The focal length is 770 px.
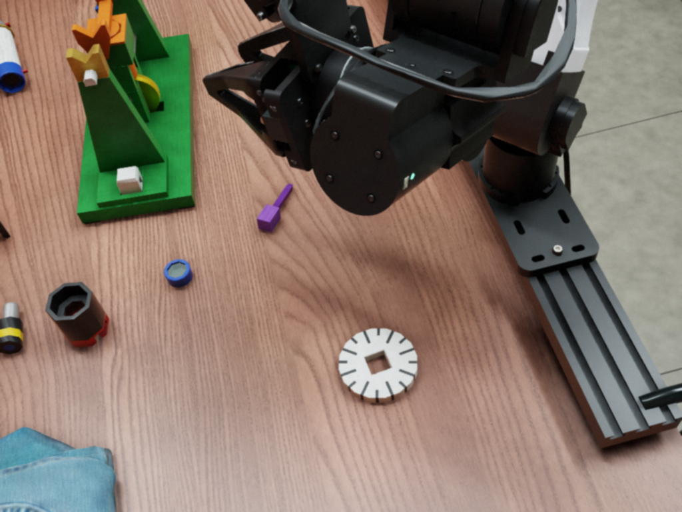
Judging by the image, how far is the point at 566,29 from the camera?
1.223ft

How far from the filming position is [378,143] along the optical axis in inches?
15.33

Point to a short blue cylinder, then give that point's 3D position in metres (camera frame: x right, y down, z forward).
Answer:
[180, 275], at (-0.146, 0.017, 0.702)

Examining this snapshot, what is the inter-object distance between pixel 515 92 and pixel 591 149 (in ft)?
4.823

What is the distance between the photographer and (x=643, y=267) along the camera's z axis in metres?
1.543

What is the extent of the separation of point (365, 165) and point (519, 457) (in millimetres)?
297

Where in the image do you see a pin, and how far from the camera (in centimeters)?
(272,213), 72.8 centimeters

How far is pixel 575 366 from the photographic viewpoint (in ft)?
1.925

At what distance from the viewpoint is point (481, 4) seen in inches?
15.70

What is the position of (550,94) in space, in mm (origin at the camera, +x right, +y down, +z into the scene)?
(150, -116, 554)

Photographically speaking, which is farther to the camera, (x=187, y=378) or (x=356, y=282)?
(x=356, y=282)

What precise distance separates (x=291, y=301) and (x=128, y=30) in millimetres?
315

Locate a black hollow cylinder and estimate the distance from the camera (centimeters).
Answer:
(78,333), 65.8 centimeters

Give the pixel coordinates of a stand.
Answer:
[123, 138]

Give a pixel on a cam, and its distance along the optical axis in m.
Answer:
(147, 86), 0.796 m

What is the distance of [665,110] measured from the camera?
1.793 m

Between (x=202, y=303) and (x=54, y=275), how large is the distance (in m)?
0.152

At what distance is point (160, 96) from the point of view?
83.6 centimetres

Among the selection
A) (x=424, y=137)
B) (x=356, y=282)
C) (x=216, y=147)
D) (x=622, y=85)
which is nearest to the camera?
(x=424, y=137)

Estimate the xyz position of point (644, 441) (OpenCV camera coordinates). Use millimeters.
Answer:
(229, 140, 582)

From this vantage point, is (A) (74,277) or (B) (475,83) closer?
(B) (475,83)

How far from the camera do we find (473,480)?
0.577 m
